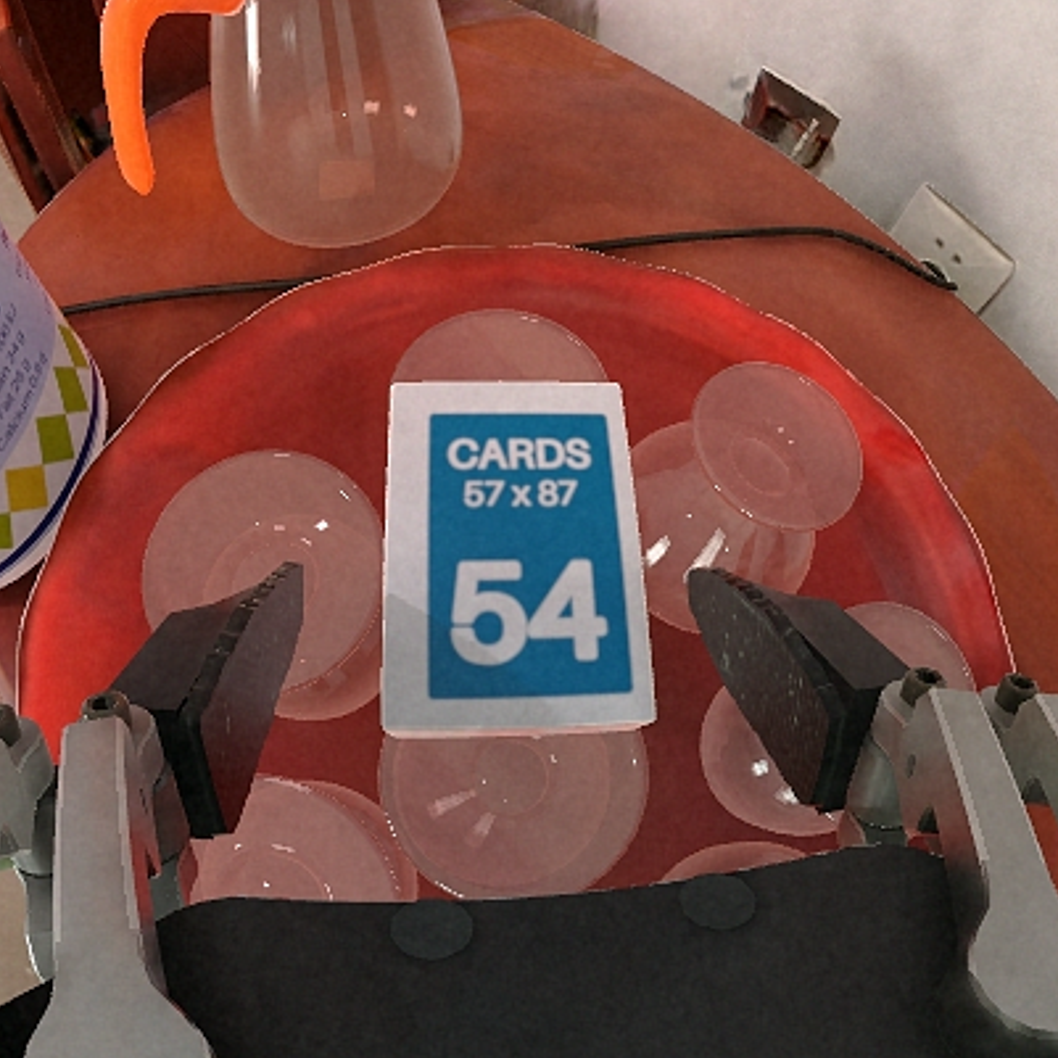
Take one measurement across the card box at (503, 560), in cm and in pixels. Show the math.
True span ≈ 5.2 cm
Endpoints: (385, 560), (640, 560)
Span in pixels = 640 - 385 = 255 px
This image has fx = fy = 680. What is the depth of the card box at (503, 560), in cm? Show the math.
Distance = focal length × true span / span in pixels = 680 × 5.2 / 255 = 13.9 cm
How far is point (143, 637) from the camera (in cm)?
22.8
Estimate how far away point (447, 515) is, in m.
0.141
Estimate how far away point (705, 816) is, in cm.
21.8
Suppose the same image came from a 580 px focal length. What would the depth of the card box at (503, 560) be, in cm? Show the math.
Distance = focal length × true span / span in pixels = 580 × 5.2 / 255 = 11.8 cm
